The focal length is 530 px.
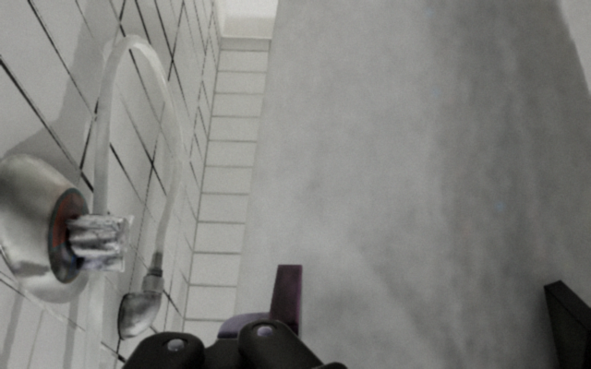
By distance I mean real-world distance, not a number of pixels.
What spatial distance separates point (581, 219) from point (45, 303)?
47.9 cm

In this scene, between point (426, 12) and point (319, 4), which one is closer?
point (426, 12)

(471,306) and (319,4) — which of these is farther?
(319,4)

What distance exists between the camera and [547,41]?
20.9cm

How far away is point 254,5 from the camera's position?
1475mm

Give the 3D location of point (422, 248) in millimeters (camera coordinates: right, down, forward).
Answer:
(36, 18, 151)

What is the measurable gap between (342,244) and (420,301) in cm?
3.5

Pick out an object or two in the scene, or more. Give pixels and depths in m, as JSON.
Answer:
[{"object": "white shower hose", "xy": [100, 142], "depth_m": 0.566}]

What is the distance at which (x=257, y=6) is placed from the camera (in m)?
1.477

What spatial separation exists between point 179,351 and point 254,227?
0.108m

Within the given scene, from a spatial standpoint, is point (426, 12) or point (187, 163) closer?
point (426, 12)

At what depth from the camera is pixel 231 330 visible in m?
0.126

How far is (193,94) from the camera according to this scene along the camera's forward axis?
1.135 meters

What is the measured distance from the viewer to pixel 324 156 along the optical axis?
0.195m

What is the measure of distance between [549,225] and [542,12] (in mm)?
106

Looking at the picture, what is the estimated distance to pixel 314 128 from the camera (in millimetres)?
206

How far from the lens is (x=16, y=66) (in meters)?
0.442

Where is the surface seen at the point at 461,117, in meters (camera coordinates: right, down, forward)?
(0.051, -0.021, 0.165)
